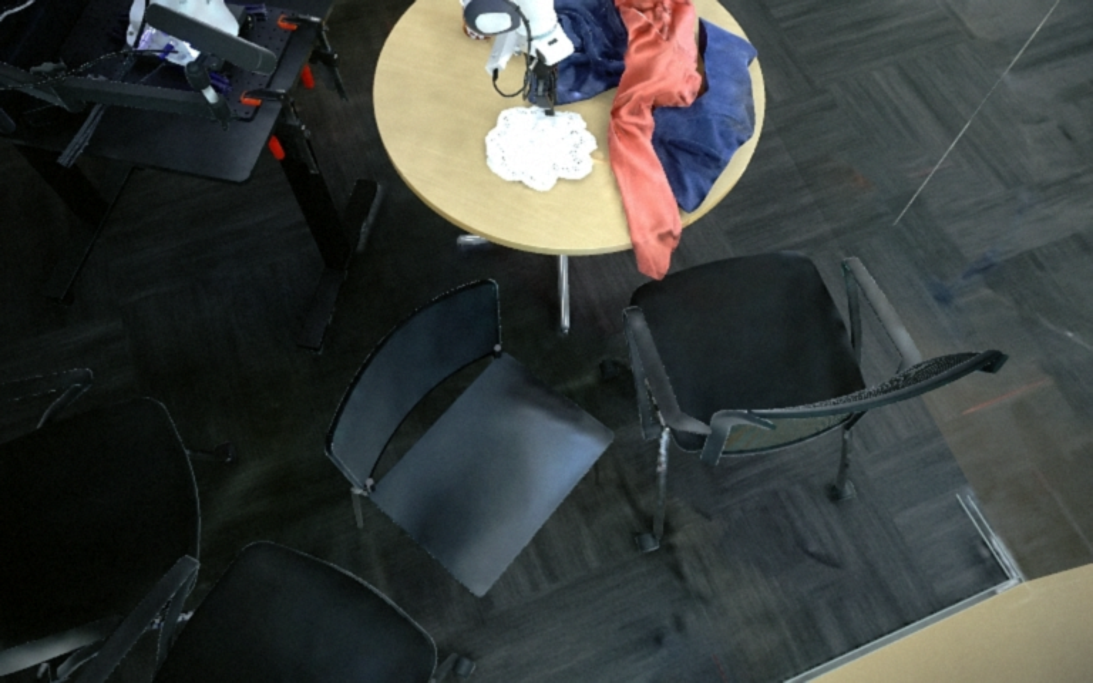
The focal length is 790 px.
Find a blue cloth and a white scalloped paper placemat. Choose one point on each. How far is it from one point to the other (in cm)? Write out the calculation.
Blue cloth: pixel (678, 137), depth ≈ 174.1 cm
White scalloped paper placemat: pixel (547, 145), depth ≈ 175.0 cm
Gap in the image plane ≈ 28.8 cm
Depth gap = 175.0 - 174.1 = 0.9 cm
Distance = √(gap in the image plane² + depth gap²) = √(28.8² + 0.9²) = 28.8 cm
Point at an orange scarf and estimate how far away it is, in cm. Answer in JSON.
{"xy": [655, 44], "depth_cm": 179.0}
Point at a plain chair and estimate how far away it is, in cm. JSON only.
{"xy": [500, 426], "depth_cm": 175.5}
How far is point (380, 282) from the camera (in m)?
2.439
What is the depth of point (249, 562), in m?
1.592
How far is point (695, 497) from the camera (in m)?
2.163
